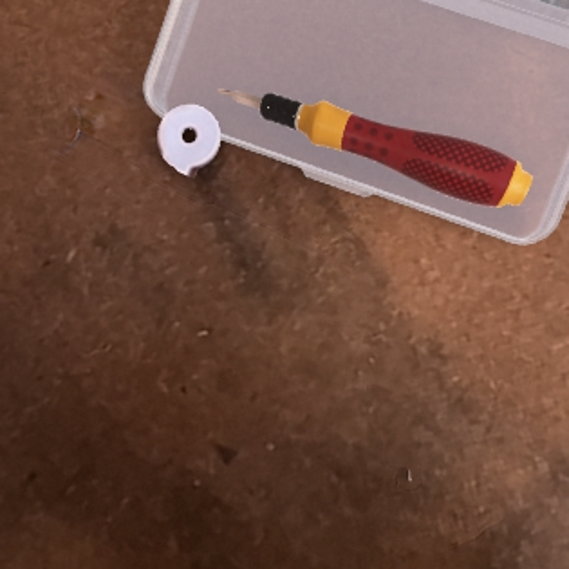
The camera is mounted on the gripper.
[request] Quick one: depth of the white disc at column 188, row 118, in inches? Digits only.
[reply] 6.4
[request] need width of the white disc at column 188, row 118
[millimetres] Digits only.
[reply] 25
